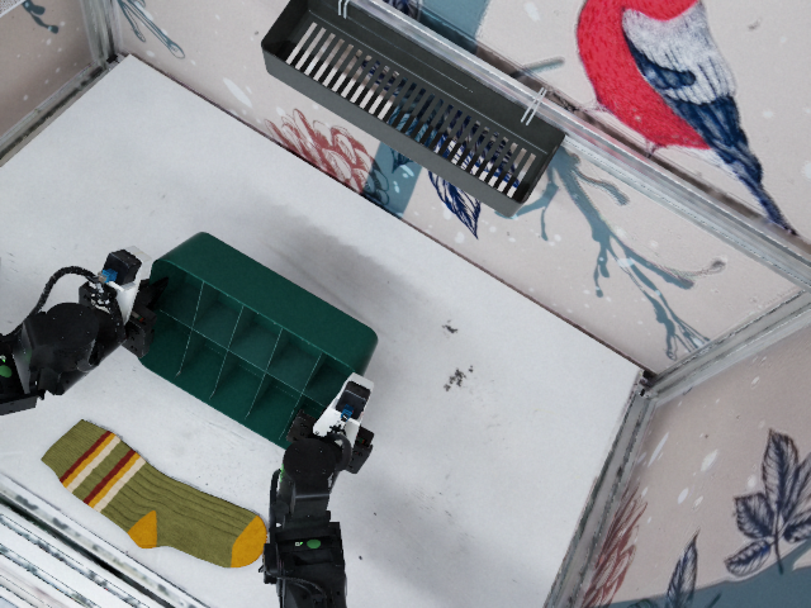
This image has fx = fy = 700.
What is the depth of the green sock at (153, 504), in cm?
98.2
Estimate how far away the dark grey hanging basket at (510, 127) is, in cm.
93.7
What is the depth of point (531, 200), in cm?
113.9
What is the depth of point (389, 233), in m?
1.283
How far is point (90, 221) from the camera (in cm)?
115.4
